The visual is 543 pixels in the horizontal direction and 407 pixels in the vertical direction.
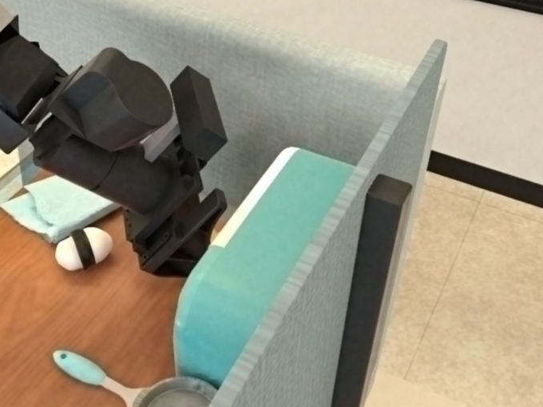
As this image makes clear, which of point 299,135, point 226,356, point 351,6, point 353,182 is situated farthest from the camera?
point 351,6

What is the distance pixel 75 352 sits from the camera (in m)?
0.66

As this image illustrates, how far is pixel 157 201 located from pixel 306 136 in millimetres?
177

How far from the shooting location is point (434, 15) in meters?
1.08

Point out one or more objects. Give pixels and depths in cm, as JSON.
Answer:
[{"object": "spatula", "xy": [91, 369], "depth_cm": 63.8}, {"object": "white egg", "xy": [94, 241], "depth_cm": 71.5}]

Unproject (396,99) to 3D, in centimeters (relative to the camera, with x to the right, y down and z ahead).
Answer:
(11.3, -9.5, 67.0)

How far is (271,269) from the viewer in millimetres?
540

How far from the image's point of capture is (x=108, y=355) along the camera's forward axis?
0.66 m

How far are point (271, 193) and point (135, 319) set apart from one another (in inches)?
7.60

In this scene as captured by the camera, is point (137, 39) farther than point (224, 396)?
Yes

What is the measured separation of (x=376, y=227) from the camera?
1.430ft

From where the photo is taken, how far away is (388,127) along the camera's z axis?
449 millimetres

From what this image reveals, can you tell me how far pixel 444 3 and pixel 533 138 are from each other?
333 millimetres

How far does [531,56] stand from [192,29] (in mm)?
514

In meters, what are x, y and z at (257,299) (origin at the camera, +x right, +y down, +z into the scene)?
(-0.010, 0.067, 0.519)

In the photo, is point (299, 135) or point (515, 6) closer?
point (299, 135)

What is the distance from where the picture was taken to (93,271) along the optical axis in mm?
730

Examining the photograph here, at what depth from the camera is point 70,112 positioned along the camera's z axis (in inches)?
22.08
